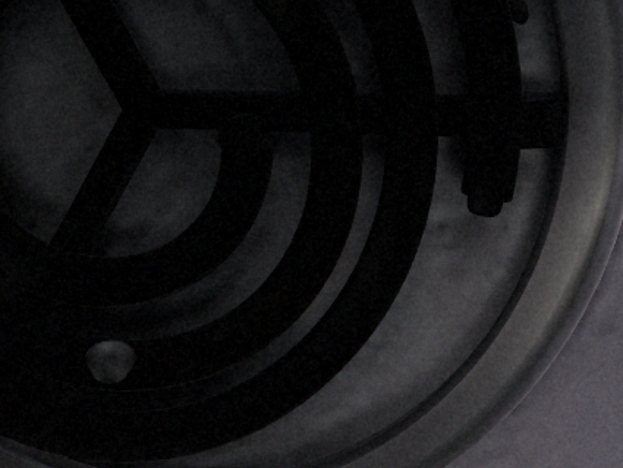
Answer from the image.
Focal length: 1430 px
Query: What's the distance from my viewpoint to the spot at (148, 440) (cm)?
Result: Its depth is about 20.2 cm.
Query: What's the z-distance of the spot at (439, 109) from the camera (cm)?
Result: About 19.0 cm.
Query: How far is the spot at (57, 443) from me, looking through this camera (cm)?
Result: It's 20.5 cm away.
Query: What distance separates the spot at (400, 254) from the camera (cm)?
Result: It's 19.1 cm away.
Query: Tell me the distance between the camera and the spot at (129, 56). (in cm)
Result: I'd estimate 19.7 cm.
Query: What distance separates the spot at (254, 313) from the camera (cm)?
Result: It's about 19.5 cm away.
